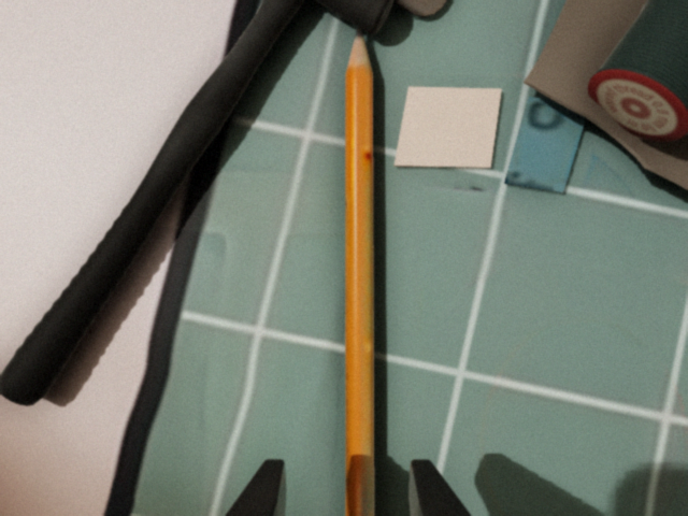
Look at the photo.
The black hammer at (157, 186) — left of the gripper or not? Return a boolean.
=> true
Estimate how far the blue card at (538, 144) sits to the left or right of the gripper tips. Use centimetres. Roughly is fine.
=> 5cm to the right
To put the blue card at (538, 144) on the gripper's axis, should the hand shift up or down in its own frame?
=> up
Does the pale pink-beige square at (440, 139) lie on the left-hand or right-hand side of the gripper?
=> right
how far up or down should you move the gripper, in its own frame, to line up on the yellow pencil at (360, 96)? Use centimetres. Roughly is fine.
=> 7cm up
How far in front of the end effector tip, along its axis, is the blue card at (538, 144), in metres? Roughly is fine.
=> about 0.07m
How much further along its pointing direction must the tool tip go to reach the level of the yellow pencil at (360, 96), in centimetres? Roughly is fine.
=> about 7cm
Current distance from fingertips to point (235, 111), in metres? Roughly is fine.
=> about 0.10m
